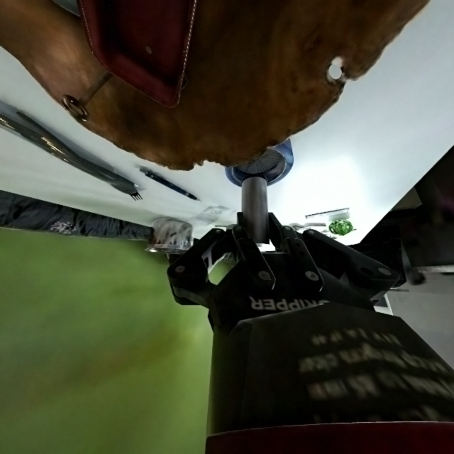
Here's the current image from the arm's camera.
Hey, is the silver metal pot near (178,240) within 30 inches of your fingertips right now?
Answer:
yes
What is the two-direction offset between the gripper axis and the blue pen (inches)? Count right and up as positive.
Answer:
(-6, +0)
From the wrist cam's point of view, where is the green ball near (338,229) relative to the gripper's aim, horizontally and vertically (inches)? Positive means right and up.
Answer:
(+13, -6)
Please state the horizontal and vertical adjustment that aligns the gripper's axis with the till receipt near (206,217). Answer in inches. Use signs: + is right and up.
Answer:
(-4, -5)
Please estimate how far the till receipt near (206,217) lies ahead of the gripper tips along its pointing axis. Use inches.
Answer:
11
